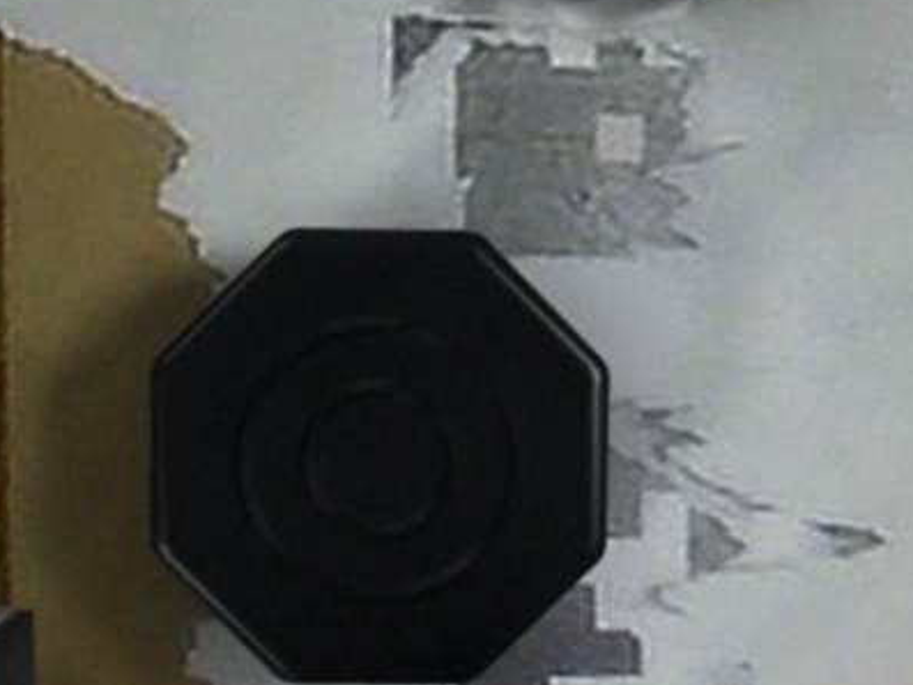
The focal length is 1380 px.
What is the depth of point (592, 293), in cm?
17.8
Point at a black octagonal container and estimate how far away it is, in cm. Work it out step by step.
Pixel: (320, 428)
Opposite edges: (149, 456), (608, 456)
Apparent size = 608 - 149 = 459 px
Real size ~ 5.0 cm
Depth = focal length * real size / apparent size = 1380 * 5.0 / 459 = 15.0 cm
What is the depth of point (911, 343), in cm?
18.0
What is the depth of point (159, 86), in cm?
17.6
